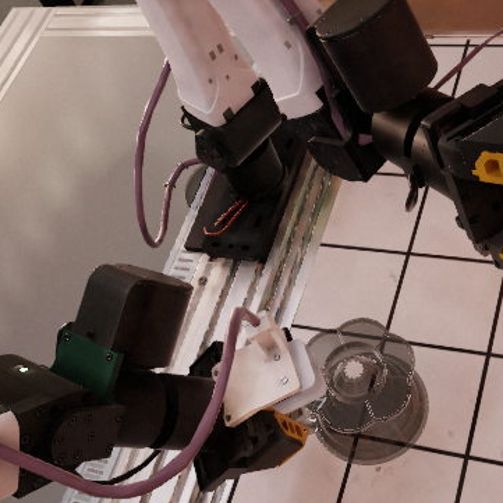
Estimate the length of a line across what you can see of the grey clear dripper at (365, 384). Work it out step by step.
Physical span: about 12.4 cm
Opposite edges: (346, 461), (381, 324)
Span in the image = sqrt((381 - 346)^2 + (461 - 324)^2) = 141 px
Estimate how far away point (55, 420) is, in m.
0.438
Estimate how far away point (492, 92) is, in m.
0.404
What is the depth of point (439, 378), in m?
0.689
